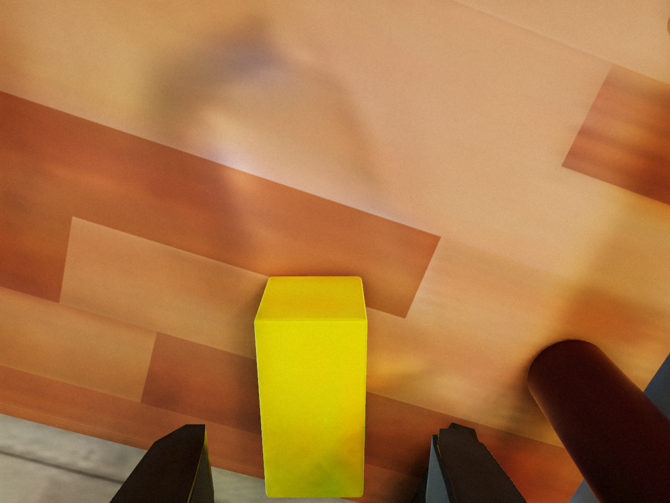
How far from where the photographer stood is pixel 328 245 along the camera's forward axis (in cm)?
14.2

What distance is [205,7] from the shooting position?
120 mm

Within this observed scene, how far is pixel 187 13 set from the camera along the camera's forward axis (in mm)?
121

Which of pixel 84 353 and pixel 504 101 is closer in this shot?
pixel 504 101

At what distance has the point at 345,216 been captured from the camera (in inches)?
5.48

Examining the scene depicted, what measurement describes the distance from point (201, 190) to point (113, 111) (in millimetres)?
31

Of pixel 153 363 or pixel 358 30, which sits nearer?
pixel 358 30

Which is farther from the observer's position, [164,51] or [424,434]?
[424,434]

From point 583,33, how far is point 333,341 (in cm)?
10.4

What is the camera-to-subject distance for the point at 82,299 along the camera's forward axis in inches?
5.85

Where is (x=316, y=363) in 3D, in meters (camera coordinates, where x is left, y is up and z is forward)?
(0.005, -0.029, 0.122)

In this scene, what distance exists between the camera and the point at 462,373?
0.158 meters

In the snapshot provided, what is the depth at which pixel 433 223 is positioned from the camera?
14.0cm

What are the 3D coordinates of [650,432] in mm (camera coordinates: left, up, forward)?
(-76, -43, 112)

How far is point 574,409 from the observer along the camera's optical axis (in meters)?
0.129

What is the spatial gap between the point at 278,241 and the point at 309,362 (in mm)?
39

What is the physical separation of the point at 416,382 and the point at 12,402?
140 millimetres

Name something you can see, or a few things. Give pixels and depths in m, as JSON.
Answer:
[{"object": "yellow rectangular block", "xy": [309, 364], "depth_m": 0.122}]
